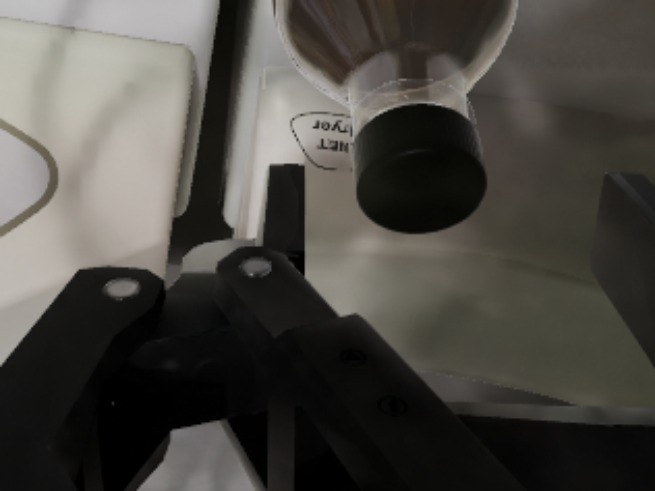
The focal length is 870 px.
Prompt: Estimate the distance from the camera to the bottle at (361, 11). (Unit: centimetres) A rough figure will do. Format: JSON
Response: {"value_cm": 21}

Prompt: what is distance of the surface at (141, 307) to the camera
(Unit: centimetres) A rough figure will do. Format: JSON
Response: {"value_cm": 11}

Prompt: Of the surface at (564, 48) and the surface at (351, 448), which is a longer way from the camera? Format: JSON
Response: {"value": "surface at (564, 48)"}

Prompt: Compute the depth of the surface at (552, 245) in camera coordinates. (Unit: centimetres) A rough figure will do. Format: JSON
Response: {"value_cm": 41}

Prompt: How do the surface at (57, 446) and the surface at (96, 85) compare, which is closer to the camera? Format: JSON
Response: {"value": "surface at (57, 446)"}

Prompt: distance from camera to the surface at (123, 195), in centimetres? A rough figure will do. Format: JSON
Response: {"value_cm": 37}

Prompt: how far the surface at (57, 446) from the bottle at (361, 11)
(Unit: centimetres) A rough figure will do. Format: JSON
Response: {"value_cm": 14}

